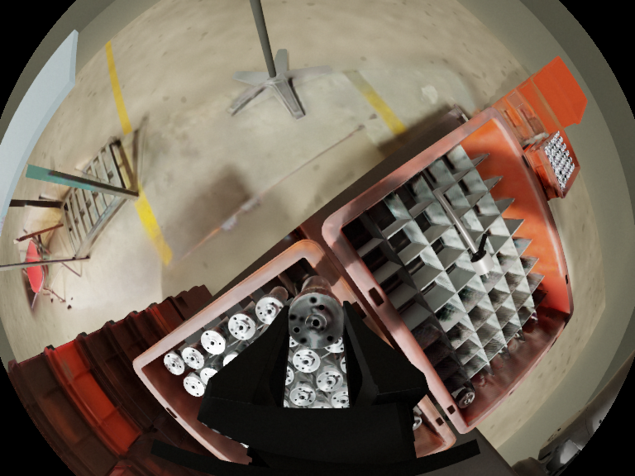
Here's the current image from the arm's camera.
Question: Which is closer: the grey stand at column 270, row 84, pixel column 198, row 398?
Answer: pixel column 198, row 398

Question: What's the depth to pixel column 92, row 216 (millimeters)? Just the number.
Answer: 1142

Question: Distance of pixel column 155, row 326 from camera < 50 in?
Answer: yes

